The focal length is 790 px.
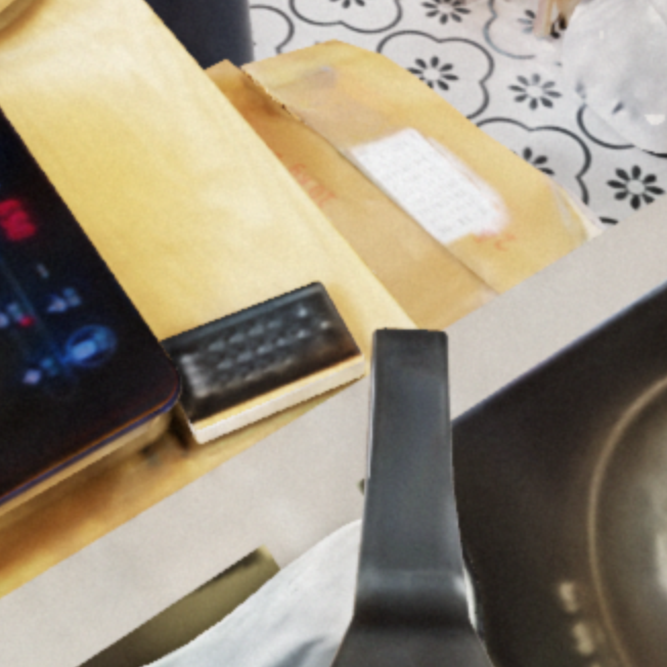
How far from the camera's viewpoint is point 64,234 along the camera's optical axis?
0.42 metres

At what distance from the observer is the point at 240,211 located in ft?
1.60

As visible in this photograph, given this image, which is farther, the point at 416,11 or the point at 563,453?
the point at 416,11

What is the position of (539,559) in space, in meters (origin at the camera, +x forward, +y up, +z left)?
(0.328, -0.096, -0.088)

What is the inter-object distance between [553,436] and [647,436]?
44 millimetres

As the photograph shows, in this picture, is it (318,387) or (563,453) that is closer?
(563,453)

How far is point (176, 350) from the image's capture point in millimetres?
417

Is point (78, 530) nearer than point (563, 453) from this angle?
No

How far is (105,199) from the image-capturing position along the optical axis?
1.613 ft

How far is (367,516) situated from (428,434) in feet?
0.11

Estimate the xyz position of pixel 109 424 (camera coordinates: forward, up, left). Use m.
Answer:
(0.369, -0.042, 0.102)

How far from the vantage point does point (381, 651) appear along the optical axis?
0.19 m

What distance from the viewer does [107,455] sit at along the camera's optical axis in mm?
407

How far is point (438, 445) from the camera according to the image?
0.23 m

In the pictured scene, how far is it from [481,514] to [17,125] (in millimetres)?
384

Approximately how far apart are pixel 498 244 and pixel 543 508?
0.37 m

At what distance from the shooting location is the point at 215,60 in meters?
1.05

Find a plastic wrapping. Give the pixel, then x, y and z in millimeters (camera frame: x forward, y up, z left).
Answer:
[606,29], at (1515, 585, -530)

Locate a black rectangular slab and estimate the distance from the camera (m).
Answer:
[320, 348], 0.418 m
